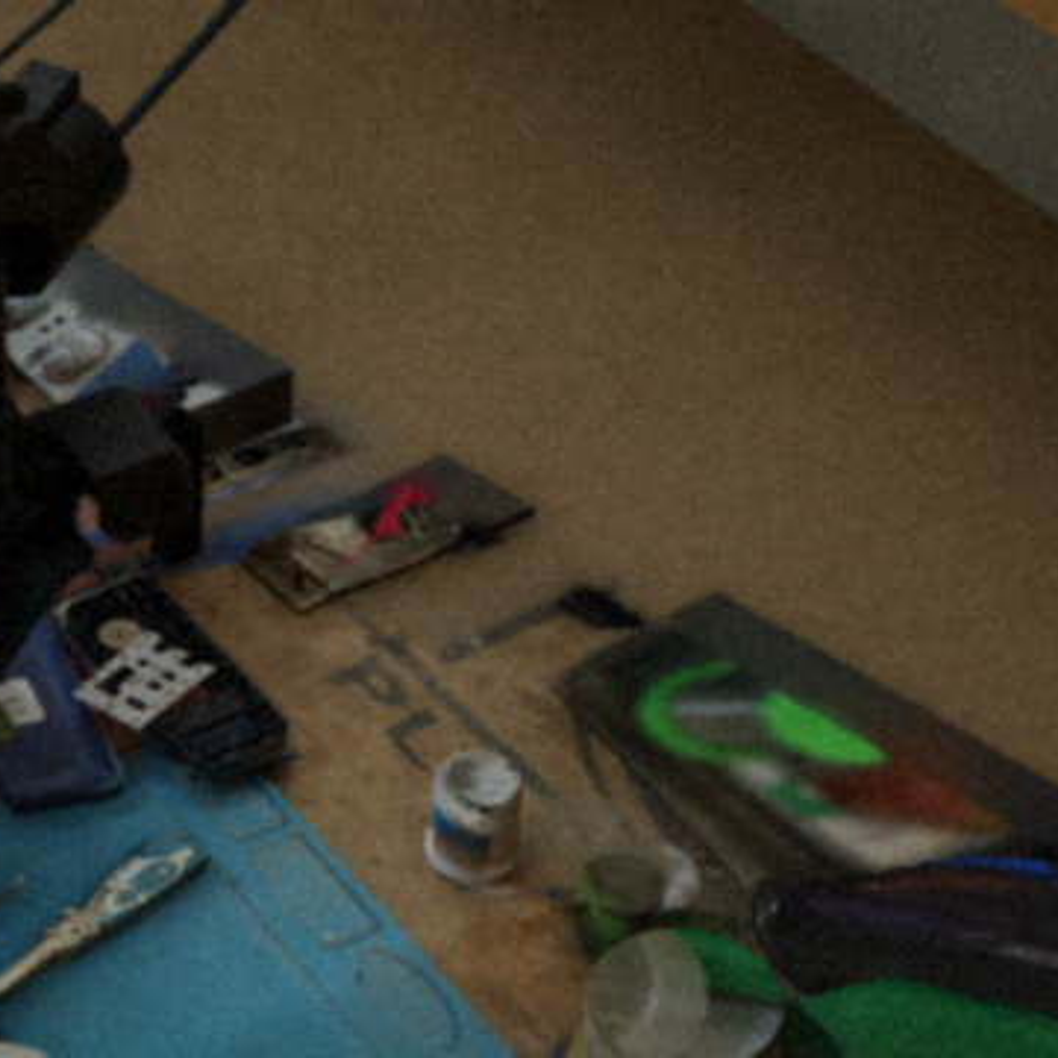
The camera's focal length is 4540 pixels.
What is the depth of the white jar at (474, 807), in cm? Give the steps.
Physical size ≈ 5.3 cm
Endpoints: (474, 750), (474, 890)
Size in the image = 890 − 750 = 140 px
Distance from the camera = focal length × physical size / size in the image = 4540 × 5.3 / 140 = 171.9 cm
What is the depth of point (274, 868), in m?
1.706
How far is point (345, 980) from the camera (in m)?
1.661
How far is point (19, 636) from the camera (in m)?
1.659
